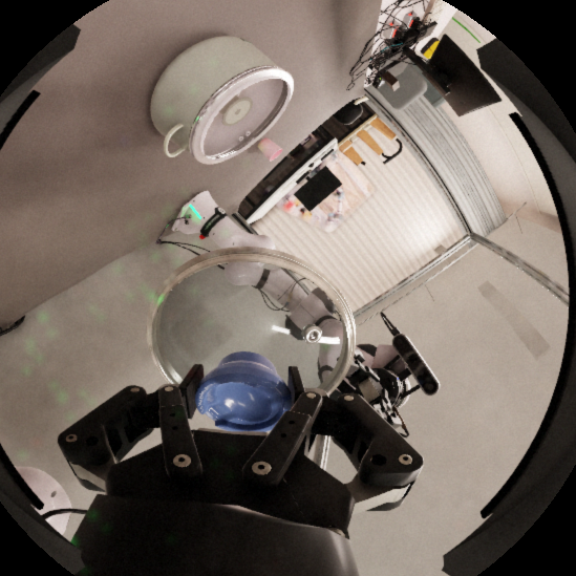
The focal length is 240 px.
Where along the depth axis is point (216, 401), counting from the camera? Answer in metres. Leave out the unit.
0.131
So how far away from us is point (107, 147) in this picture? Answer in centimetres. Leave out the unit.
28.7
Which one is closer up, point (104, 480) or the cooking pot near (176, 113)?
point (104, 480)
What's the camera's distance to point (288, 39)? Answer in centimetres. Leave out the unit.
33.5
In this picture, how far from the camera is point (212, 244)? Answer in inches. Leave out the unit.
47.4
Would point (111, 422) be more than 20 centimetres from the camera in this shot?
nope
